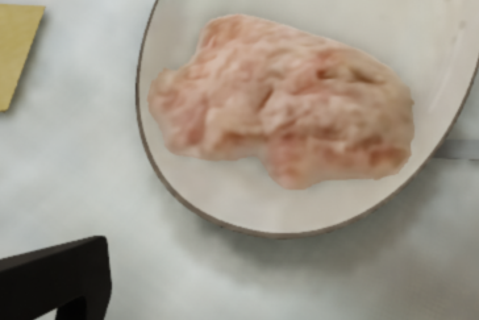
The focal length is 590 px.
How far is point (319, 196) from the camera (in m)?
0.306
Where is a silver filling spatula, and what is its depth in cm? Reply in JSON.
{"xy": [458, 148], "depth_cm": 34.0}
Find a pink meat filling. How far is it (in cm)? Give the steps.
Position in the image: (240, 73)
Endpoints: (163, 68), (410, 146)
Size in the image = √((410 − 163)² + (146 − 68)²) = 259 px
True size ≈ 14.7 cm
Depth = focal length × true size / size in the image = 590 × 14.7 / 259 = 33.5 cm
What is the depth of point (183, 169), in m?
0.308
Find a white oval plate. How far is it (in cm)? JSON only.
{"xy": [428, 11], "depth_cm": 38.2}
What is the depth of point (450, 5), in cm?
37.8
